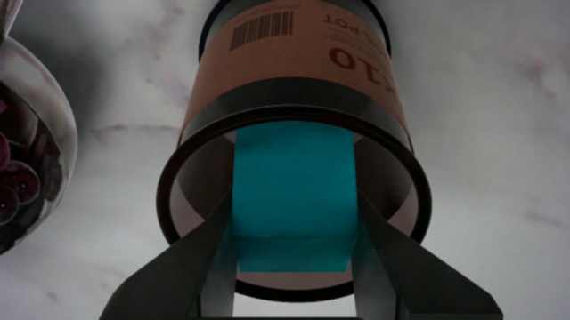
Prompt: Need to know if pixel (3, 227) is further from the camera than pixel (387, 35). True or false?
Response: true

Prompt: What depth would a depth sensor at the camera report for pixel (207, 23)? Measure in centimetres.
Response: 24.5 centimeters

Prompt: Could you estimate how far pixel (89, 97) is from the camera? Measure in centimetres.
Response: 27.8 centimeters

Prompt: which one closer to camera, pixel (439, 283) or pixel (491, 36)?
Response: pixel (439, 283)

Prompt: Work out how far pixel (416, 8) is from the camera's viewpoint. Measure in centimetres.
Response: 24.7 centimeters

